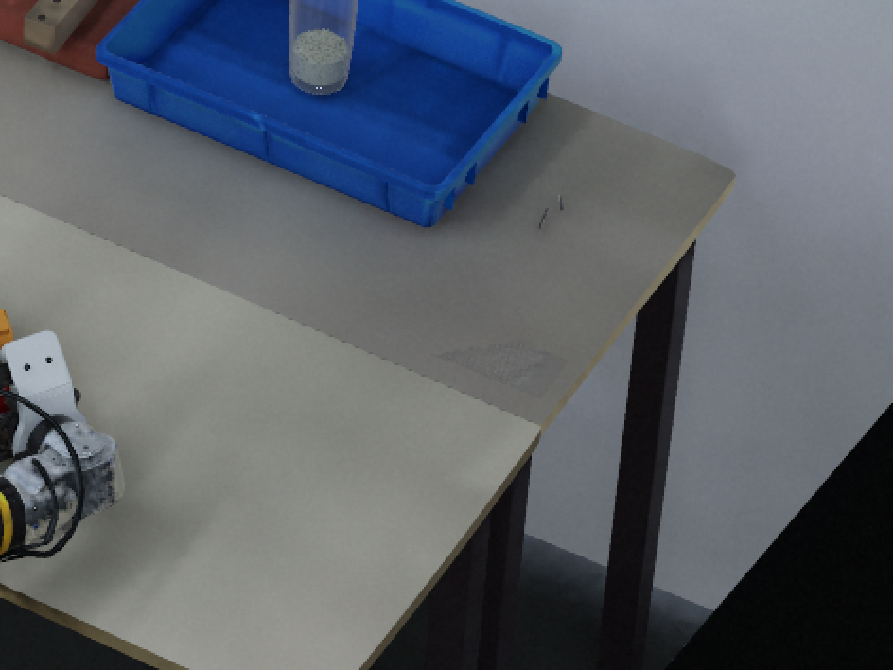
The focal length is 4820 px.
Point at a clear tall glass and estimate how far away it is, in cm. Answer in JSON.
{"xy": [322, 44], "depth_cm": 437.5}
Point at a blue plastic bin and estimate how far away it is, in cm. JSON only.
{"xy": [210, 61], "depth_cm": 445.0}
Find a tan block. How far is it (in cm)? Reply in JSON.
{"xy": [65, 14], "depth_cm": 438.2}
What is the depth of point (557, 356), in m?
4.179
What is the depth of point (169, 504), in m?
4.022
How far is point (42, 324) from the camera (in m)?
4.179
